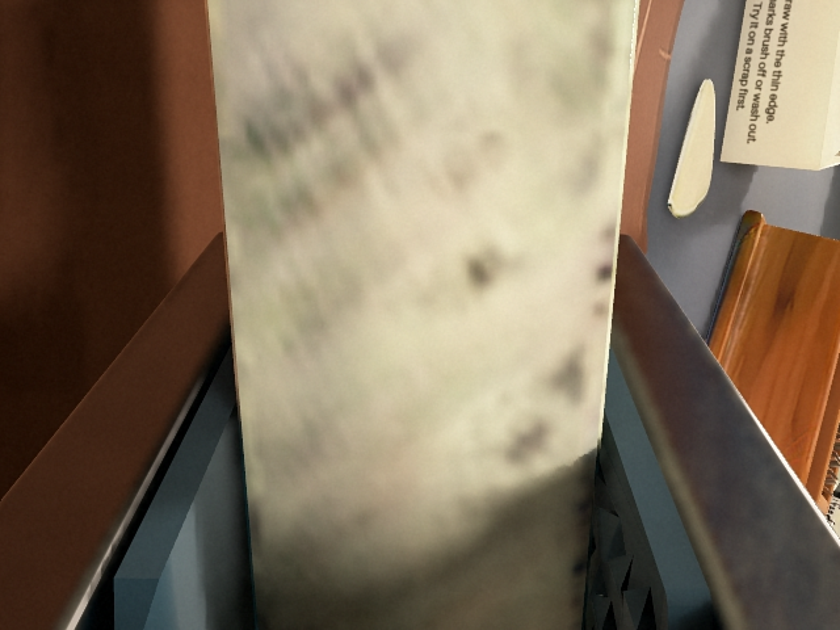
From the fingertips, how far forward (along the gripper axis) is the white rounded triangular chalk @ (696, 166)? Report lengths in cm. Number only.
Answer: 30.7
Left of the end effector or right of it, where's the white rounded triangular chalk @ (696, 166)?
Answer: right
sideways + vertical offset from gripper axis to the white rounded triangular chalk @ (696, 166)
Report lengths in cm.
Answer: right by 10.6, down by 5.5
